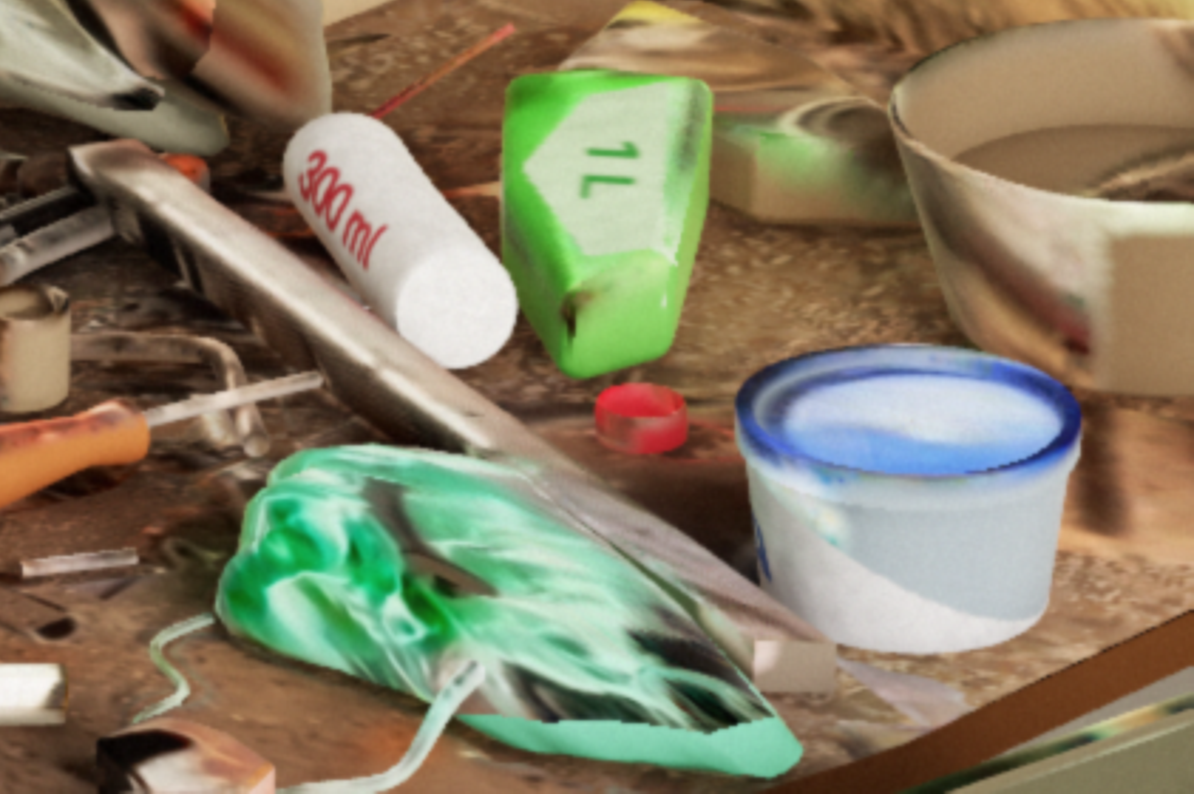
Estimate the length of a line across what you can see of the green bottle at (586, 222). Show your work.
Actual span ≈ 8.2 cm
Edges: (501, 222), (703, 222)
Span in pixels = 703 − 501 = 202 px
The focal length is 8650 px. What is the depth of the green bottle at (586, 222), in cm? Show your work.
Distance from the camera = focal length × actual span / span in pixels = 8650 × 8.2 / 202 = 351.1 cm
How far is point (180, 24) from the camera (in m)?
3.514
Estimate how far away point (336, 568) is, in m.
3.136
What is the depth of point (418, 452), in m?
3.228
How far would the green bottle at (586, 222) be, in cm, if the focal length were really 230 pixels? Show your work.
Distance from the camera = focal length × actual span / span in pixels = 230 × 8.2 / 202 = 9.3 cm
